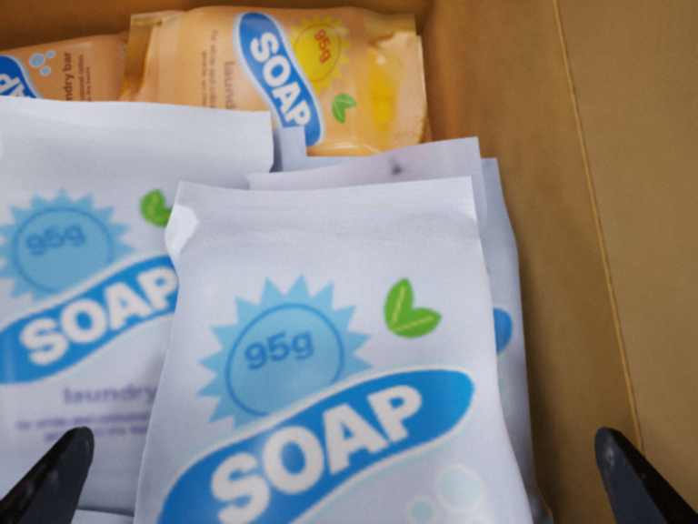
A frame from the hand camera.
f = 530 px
The surface at x=227, y=206 is how far from the camera?
Approximately 13.7cm
Please give distance of the surface at x=5, y=291 from the surface at x=398, y=91.
Approximately 18.8cm
Which one's nearer, the surface at x=660, y=216 or the surface at x=398, y=91?
The surface at x=660, y=216
Which one is closer up, the surface at x=130, y=390 or the surface at x=660, y=418?
The surface at x=660, y=418
Give the depth of the surface at x=5, y=291 relative to the camera.
Approximately 13.5cm
does the camera sit more than 22cm from the surface at x=383, y=279
No
